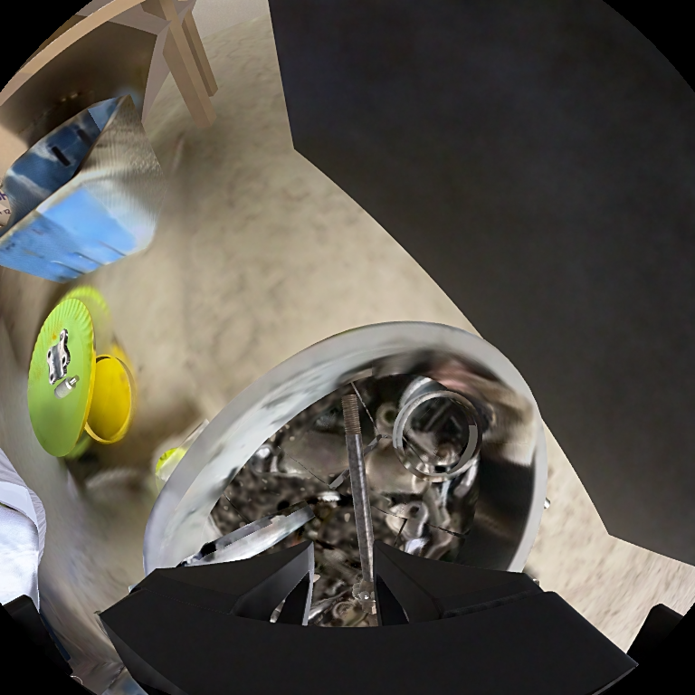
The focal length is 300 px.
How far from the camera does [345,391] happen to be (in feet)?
0.592

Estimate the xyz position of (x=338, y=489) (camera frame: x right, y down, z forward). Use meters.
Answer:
(-0.005, 0.085, 0.165)

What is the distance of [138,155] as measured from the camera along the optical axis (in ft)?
0.644

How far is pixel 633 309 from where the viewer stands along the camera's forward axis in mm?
77

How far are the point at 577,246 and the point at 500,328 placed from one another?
0.297 ft

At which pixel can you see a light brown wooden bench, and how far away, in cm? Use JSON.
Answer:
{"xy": [193, 64], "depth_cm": 20.3}

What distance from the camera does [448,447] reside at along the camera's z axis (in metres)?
0.168

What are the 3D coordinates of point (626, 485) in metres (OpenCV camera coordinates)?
(0.190, 0.094, 0.122)

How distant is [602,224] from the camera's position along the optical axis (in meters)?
0.071

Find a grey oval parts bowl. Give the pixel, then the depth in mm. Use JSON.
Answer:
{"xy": [478, 376], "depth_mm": 150}

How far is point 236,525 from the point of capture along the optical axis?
157 mm

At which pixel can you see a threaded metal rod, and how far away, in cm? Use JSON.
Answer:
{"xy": [364, 528], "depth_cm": 14.8}

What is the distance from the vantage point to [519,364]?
177 mm

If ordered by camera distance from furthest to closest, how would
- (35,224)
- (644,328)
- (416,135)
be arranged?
(35,224), (416,135), (644,328)

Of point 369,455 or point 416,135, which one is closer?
point 416,135

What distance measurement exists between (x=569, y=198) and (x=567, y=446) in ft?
0.599

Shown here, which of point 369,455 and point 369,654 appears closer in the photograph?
point 369,654

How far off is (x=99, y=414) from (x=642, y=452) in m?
0.433

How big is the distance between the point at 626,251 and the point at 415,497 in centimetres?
16.9

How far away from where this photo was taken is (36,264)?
0.188 meters

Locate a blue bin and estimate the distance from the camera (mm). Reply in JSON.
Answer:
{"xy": [92, 188], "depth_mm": 151}
